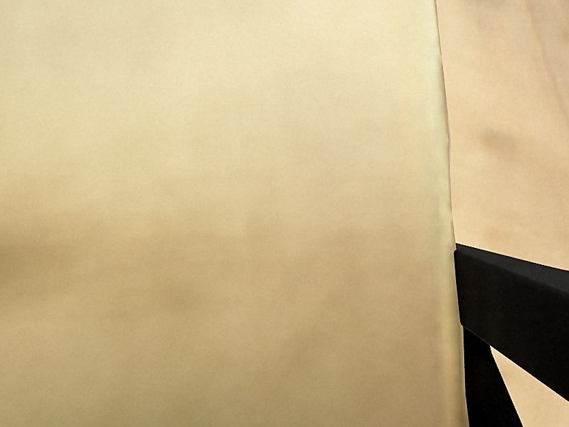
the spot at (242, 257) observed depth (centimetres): 9.9
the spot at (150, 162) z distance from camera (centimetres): 10.2
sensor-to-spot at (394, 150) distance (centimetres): 10.3
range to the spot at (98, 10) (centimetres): 10.8
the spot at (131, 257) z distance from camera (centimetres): 9.9
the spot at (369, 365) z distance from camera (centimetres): 9.5
